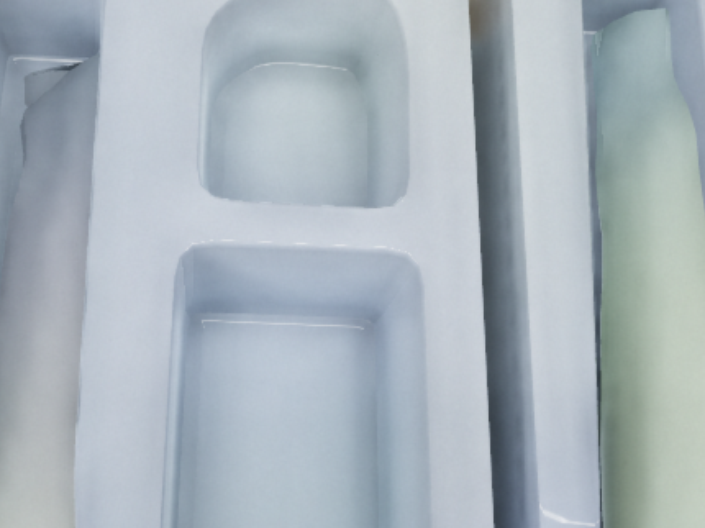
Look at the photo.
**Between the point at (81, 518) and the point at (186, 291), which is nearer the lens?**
The point at (81, 518).

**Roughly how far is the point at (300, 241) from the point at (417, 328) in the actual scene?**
Approx. 0.9 in.

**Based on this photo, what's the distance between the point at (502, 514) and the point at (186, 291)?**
Approx. 2.6 in.

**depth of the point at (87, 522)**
Approx. 6.9 in.

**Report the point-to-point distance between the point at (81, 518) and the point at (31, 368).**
Approx. 1.2 in.

